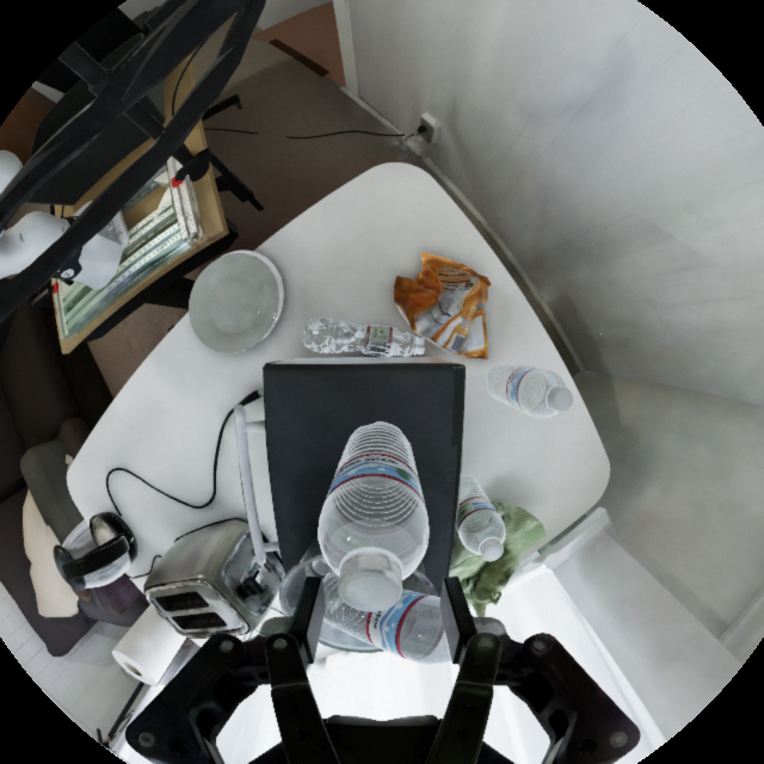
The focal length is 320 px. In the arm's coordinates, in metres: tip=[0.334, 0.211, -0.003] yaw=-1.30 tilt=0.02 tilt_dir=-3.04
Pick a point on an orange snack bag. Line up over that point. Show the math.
Orange snack bag: at (435, 297)
Where the gripper would land: (382, 566)
Error right in the image ≈ 0.073 m
Error up in the image ≈ 0.179 m
Image right, in the arm's axes = (cos(yaw), sin(yaw)) = (cos(-1.30), sin(-1.30)) = (0.267, -0.964)
Image up, in the arm's axes = (-sin(yaw), cos(yaw)) = (0.964, 0.267)
Move = error right * image right + error up * image up = 0.073 * (0.267, -0.964) + 0.179 * (0.964, 0.267) = (0.192, -0.023) m
Target = tip + move = (0.334, 0.211) + (0.192, -0.023) = (0.526, 0.188) m
Distance to move = sqrt(0.192^2 + (-0.023)^2) = 0.193 m
Lined up before the move (within 0.02 m)? 0.193 >= 0.02, so no
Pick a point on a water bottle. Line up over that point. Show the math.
Water bottle: at (525, 384)
Where the gripper would land: (382, 566)
Error right in the image ≈ 0.171 m
Error up in the image ≈ 0.068 m
Image right, in the arm's axes = (cos(yaw), sin(yaw)) = (cos(-1.30), sin(-1.30)) = (0.267, -0.964)
Image up, in the arm's axes = (-sin(yaw), cos(yaw)) = (0.964, 0.267)
Move = error right * image right + error up * image up = 0.171 * (0.267, -0.964) + 0.068 * (0.964, 0.267) = (0.111, -0.147) m
Target = tip + move = (0.334, 0.211) + (0.111, -0.147) = (0.445, 0.064) m
Distance to move = sqrt(0.111^2 + (-0.147)^2) = 0.184 m
Lined up before the move (within 0.02 m)? 0.184 >= 0.02, so no
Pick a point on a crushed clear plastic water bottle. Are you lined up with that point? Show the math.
Crushed clear plastic water bottle: at (336, 331)
Where the gripper would land: (382, 566)
Error right in the image ≈ -0.067 m
Error up in the image ≈ 0.132 m
Image right, in the arm's axes = (cos(yaw), sin(yaw)) = (cos(-1.30), sin(-1.30)) = (0.267, -0.964)
Image up, in the arm's axes = (-sin(yaw), cos(yaw)) = (0.964, 0.267)
Move = error right * image right + error up * image up = -0.067 * (0.267, -0.964) + 0.132 * (0.964, 0.267) = (0.109, 0.100) m
Target = tip + move = (0.334, 0.211) + (0.109, 0.100) = (0.443, 0.311) m
Distance to move = sqrt(0.109^2 + 0.100^2) = 0.148 m
Lined up (within 0.02 m)? 0.148 >= 0.02, so no
